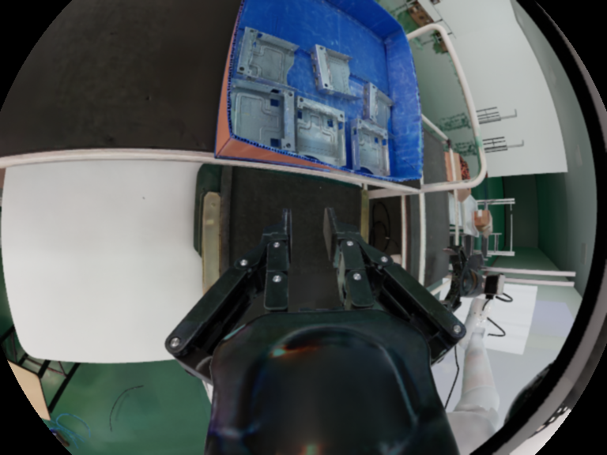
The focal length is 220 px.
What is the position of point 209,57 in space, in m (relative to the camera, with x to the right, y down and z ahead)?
(-0.159, -0.287, 0.277)

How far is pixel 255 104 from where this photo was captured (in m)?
0.316

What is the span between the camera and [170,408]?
976 mm

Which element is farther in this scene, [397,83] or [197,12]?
[397,83]

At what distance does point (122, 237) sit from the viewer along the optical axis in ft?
1.294

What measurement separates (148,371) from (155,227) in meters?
1.188

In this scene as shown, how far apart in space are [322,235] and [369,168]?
0.882ft

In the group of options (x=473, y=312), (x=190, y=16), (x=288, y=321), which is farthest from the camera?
(x=473, y=312)

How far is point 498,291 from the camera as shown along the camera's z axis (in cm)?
34.3

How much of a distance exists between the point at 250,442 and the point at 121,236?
1.774ft

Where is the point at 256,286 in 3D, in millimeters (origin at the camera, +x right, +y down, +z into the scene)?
(-25, 31, 114)

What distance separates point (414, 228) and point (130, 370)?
1.855 metres

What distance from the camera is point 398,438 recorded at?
0.032m

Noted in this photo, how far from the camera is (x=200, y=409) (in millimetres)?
1101

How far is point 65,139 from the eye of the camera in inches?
6.36

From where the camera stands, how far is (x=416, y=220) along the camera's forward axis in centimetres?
107.7

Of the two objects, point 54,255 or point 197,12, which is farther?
point 54,255
